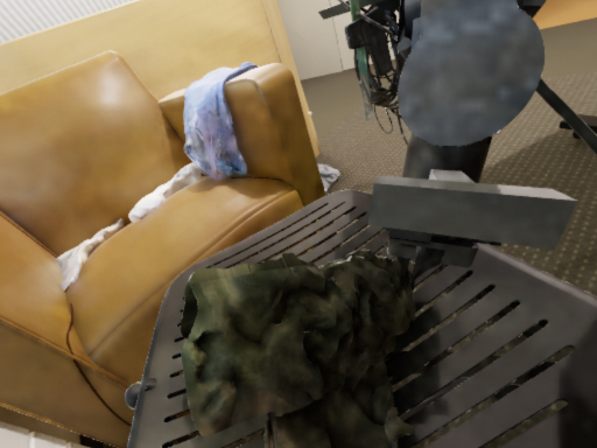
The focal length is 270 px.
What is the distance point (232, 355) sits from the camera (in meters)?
0.198

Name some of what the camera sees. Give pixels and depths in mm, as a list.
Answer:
- camouflage cloth (327, 398): 231 mm
- blue cloth (204, 112): 647 mm

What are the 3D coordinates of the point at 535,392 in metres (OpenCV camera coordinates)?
(0.195, 0.140, 0.218)

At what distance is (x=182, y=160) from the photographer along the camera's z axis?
1004 mm

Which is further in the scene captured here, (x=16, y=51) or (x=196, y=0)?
(x=196, y=0)

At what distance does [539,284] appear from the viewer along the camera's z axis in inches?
10.58

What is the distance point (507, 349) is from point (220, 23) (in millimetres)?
1586

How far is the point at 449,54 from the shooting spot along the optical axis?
0.134 meters

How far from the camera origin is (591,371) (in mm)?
210

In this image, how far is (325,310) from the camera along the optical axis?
0.747 ft

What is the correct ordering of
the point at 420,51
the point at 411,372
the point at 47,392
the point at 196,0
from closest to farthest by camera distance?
1. the point at 420,51
2. the point at 411,372
3. the point at 47,392
4. the point at 196,0

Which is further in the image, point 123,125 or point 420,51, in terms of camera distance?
point 123,125

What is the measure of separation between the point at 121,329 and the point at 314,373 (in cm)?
44.1

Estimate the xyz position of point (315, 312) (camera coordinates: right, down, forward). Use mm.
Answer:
(14, 78, 230)

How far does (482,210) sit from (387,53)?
1.803 feet

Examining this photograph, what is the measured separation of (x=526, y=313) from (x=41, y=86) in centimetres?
119.2

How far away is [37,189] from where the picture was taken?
73.9 centimetres

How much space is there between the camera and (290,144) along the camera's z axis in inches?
25.71
